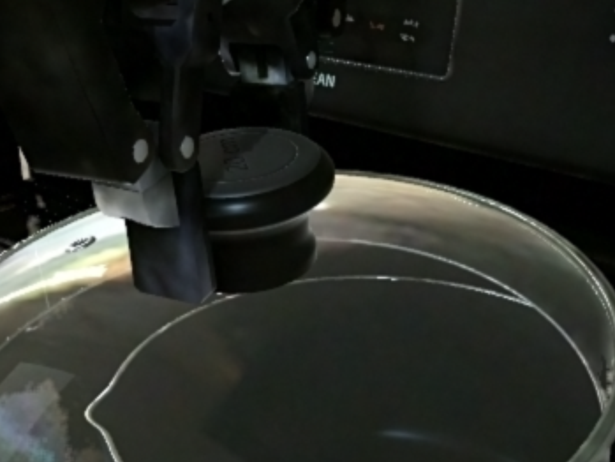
Of the point at <612, 304> and the point at <155, 221>, nearest the camera position is the point at <155, 221>.
The distance from the camera to the point at <111, 150> is 19.7 centimeters.
Compared with the point at <136, 228>, the point at <548, 156> is farther from the lens by 23.5 centimeters.
From the lens, the point at <154, 76> is about 22.2 centimeters away.
The vector from the point at <111, 150> to the point at <548, 156> has a length of 32.4 centimeters.
